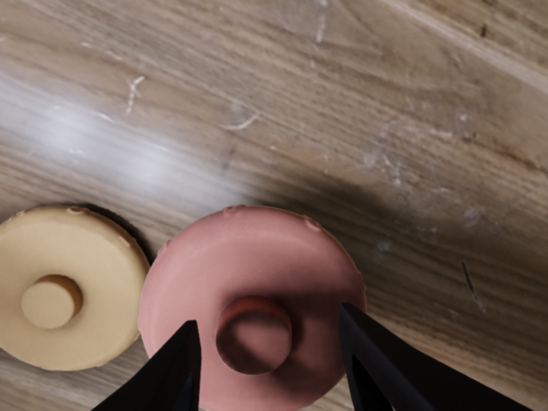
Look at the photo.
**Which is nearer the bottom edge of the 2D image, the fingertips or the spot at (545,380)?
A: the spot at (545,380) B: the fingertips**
A

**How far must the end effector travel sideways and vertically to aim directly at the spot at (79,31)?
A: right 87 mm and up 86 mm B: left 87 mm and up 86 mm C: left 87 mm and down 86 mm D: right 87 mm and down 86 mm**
B

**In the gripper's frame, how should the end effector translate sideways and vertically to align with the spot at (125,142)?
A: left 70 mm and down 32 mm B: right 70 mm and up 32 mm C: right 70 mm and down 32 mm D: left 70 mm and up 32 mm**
D

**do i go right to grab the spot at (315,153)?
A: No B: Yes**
B

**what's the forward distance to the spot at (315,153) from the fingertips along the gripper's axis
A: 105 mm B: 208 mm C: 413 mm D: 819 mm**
A

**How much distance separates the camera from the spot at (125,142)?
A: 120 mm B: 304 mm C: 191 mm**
C

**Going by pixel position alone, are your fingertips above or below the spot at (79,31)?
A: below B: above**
A

